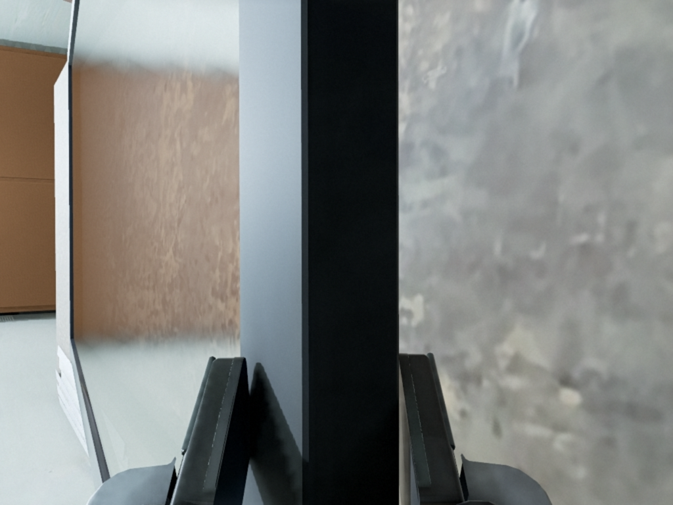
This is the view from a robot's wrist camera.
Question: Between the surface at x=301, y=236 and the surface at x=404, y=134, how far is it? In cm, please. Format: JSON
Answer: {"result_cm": 23.7}

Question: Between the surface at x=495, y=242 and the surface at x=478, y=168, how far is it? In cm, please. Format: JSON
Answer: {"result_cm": 3.5}

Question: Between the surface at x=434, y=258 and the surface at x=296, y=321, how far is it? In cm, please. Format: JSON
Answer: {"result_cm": 21.1}

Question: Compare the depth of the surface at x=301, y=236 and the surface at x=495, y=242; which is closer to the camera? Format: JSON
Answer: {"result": "surface at x=301, y=236"}

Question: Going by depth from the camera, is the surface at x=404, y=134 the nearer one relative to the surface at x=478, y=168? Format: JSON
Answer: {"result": false}

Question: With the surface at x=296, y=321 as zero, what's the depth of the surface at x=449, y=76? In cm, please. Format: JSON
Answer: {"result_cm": 19.4}

